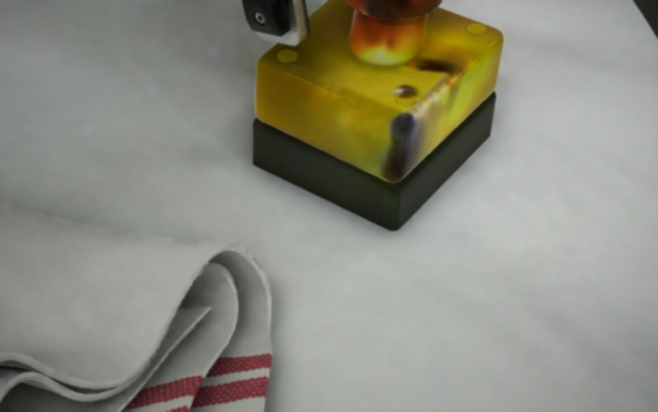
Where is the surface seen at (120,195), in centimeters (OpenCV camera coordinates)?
(-8.3, -0.4, 54.8)

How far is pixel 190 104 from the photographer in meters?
0.59

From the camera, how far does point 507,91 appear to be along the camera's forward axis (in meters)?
0.60

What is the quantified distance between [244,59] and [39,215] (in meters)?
0.15

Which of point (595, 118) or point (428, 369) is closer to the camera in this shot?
point (428, 369)

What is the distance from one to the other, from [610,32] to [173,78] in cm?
20.2

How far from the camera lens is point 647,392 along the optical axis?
480 mm

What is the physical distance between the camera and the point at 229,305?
0.48m

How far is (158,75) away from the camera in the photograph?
1.980 feet

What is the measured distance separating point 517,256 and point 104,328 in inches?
6.39

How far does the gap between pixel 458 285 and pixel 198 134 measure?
13.3cm

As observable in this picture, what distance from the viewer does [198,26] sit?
631 mm

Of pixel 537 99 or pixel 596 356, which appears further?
pixel 537 99

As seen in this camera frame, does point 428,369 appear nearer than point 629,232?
Yes

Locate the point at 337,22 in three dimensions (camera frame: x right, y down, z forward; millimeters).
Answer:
(3, -73, 547)

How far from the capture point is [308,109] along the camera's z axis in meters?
0.53

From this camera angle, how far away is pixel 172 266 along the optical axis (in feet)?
1.52
